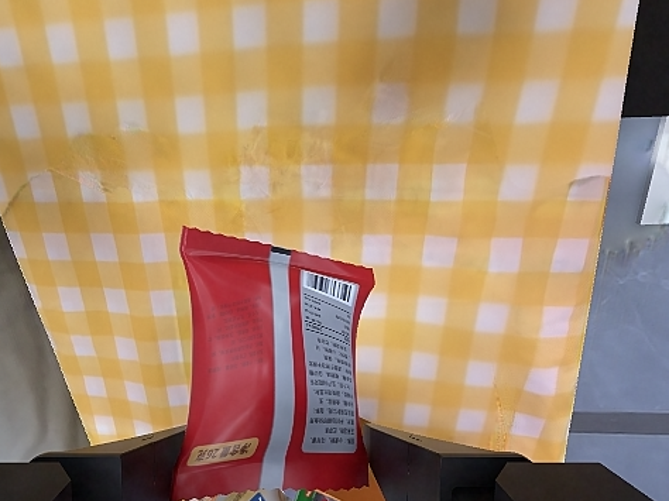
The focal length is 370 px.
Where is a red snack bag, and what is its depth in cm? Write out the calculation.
Position in the image: (281, 301)
Edge pixels: (269, 490), (279, 247)
Apparent span = √((279 - 269)² + (490 - 247)²) = 243 px
True span ≈ 9.9 cm
Distance = focal length × true span / apparent span = 370 × 9.9 / 243 = 15.1 cm
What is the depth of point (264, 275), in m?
0.155
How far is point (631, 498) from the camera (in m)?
0.088
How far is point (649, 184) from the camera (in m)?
0.625
